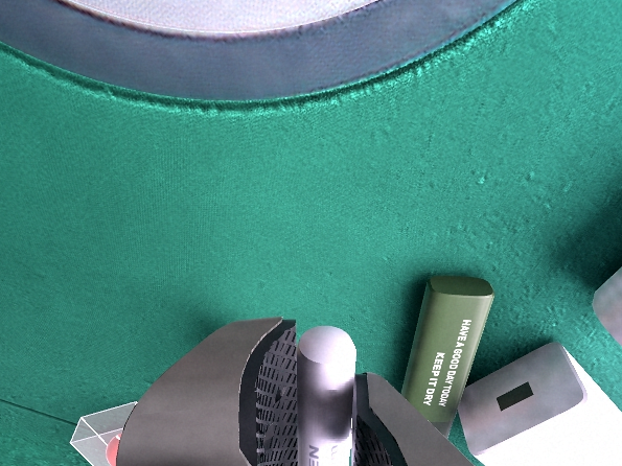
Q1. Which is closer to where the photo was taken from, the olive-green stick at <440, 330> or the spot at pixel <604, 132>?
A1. The spot at pixel <604, 132>

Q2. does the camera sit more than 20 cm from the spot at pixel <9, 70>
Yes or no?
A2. No

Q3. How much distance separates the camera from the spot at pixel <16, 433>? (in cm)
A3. 24.1 cm

